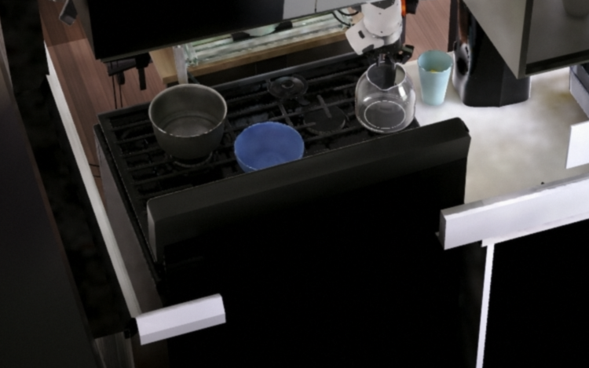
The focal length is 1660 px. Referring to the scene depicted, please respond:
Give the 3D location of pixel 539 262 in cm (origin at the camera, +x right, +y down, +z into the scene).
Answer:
(60.7, 19.5, 410.6)

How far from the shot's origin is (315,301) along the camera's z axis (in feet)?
13.127

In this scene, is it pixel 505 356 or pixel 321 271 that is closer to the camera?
pixel 321 271

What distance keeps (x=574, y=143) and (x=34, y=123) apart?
4.509 ft

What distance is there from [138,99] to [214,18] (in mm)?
2467

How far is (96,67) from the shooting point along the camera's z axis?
5.763 meters

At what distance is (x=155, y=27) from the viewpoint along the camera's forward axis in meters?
3.174

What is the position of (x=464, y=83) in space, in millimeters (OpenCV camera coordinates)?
(432, -256, 4210)

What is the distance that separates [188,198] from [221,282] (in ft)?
1.036

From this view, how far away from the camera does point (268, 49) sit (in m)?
4.502

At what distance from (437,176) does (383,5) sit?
435mm

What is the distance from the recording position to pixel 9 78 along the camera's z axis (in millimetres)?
5483

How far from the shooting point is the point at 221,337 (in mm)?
3971

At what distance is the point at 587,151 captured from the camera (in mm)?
3834

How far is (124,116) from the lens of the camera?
419.4 centimetres

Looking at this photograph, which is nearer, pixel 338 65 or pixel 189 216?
pixel 189 216

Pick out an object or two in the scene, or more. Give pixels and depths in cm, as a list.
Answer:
- grey pot (176,125): 414.7 cm
- light teal cup (427,61): 421.8 cm
- glass coffee carafe (383,107): 405.3 cm
- black stovetop (104,121): 416.9 cm

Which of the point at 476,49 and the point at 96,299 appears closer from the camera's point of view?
the point at 96,299
